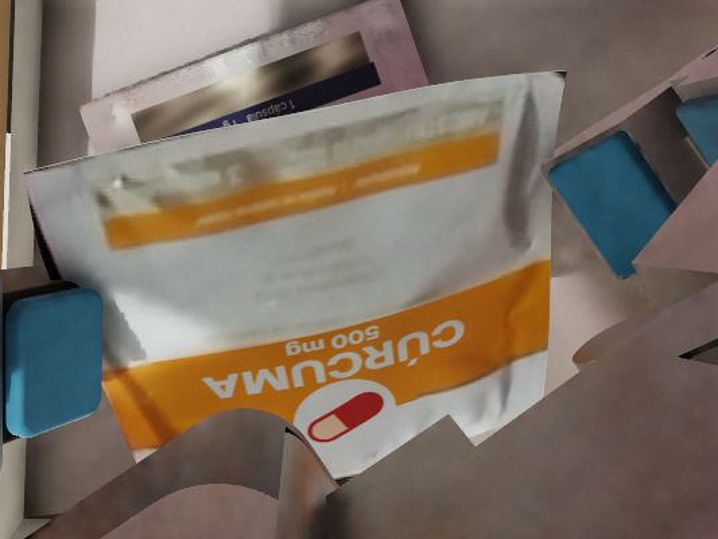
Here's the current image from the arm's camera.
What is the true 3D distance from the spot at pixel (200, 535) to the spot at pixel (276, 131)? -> 108 millimeters
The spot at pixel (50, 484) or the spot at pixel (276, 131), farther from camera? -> The more distant is the spot at pixel (50, 484).
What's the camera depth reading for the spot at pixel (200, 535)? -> About 33 millimeters.
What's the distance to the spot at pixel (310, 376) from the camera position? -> Maybe 173 millimeters.
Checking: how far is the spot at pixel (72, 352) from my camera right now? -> Roughly 146 millimeters.
